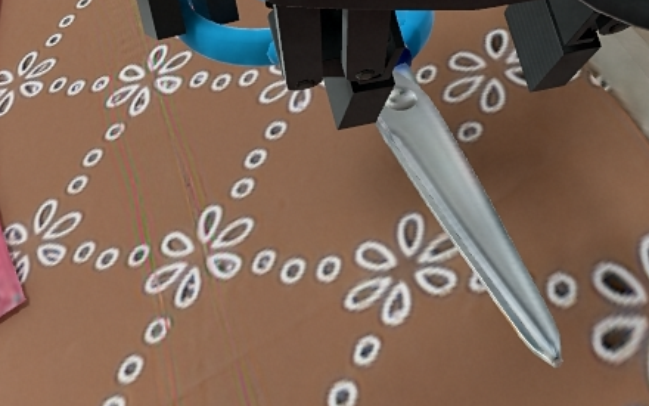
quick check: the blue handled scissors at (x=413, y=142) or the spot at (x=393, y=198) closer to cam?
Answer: blue handled scissors at (x=413, y=142)
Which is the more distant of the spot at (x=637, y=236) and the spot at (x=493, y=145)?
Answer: spot at (x=493, y=145)
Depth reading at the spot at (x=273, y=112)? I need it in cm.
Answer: 35.5
